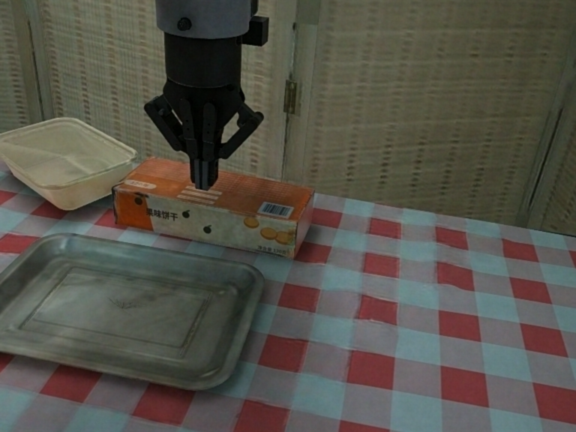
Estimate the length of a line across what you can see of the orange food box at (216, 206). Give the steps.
Actual size ≈ 23.4 cm
Endpoints: (113, 186), (310, 225)
Size in the image = √((310 - 113)² + (225 - 186)²) = 201 px
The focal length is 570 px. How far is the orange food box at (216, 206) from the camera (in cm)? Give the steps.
Depth = focal length × actual size / size in the image = 570 × 23.4 / 201 = 66.4 cm
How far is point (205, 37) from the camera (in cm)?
51.2
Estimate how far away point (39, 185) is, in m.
0.645
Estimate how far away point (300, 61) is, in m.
0.815
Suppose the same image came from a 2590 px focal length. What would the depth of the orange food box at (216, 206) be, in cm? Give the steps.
Depth = focal length × actual size / size in the image = 2590 × 23.4 / 201 = 301.5 cm
